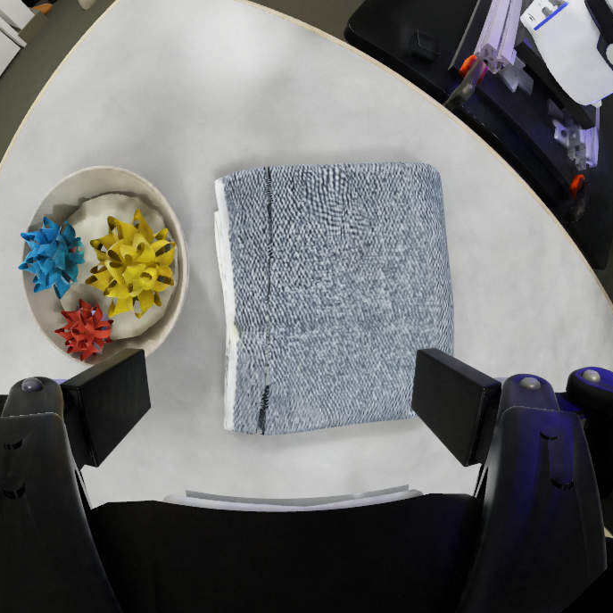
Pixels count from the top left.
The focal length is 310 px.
**Question:** how much further does the gripper need to advance to be level with the folded gray blue towel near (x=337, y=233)
Answer in cm. Just the number.
**Answer:** 14.0

**Question:** How far ahead of the fingertips is the yellow gift bow near (x=120, y=271), measured along the gripper's pointing direction, in cm? Just the number.
**Answer:** 8.4

**Question:** In the wrist view, how should the gripper be shifted to sit in line with the yellow gift bow near (x=120, y=271), in cm? Just the number. Count right and down as positive.
**Answer:** (-10.5, -3.1)

**Question:** From the fingertips, how would one move along the gripper's axes to arrive at the blue gift bow near (x=62, y=266), in cm? Just the number. Count right and down and forward as positive.
**Answer:** (-15.5, -3.5, 8.0)

**Question:** left or right for the folded gray blue towel
**Answer:** right

**Question:** Give me the fingertip distance to the red gift bow near (x=89, y=328). Answer in cm. Just the number.
**Answer:** 16.5

**Question:** Which direction and how far sideways to align the fingertips with the spot at (x=252, y=397), in cm? Just the number. Use signs: + is right.
**Answer:** -2.2

**Question:** how far forward along the approach axis is the spot at (x=366, y=335) relative to the finger tips
Answer in cm. Just the number.
**Answer:** 14.6

